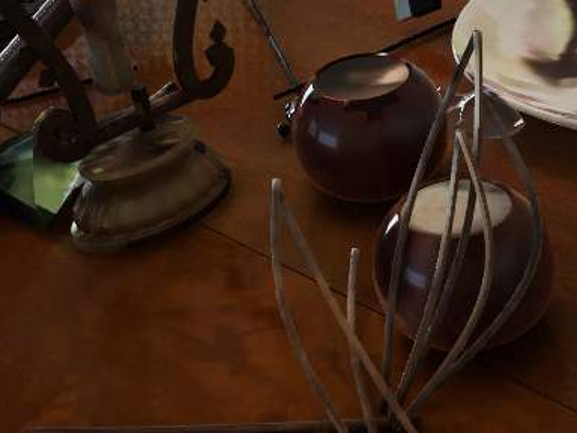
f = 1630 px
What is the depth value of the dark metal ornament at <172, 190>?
I'd estimate 75.8 centimetres.

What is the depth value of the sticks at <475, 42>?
It's about 62.0 centimetres away.

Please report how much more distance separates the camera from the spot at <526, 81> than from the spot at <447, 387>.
Around 17.2 centimetres, I think.

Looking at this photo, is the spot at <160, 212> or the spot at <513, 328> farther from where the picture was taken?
It's the spot at <160, 212>.

